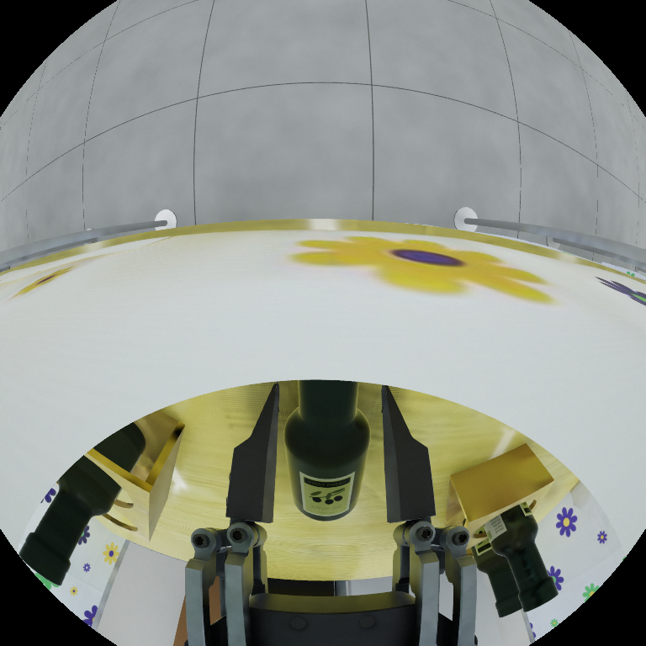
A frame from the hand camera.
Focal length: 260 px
depth of the dark green oil bottle seen at column 312, row 439	11.5 cm
depth to the light wooden bottle rack seen at column 148, row 470	18.8 cm
3D dist pixel column 66, row 180 to the light wooden bottle rack seen at column 148, row 470	137.3 cm
farther item, the small wooden bottle rack seen at column 523, row 477 vs pixel column 389, row 473	the small wooden bottle rack seen at column 523, row 477
pixel column 169, row 428 z distance from camera	16.1 cm
pixel column 507, row 511 vs pixel column 66, row 180 closest	pixel column 507, row 511
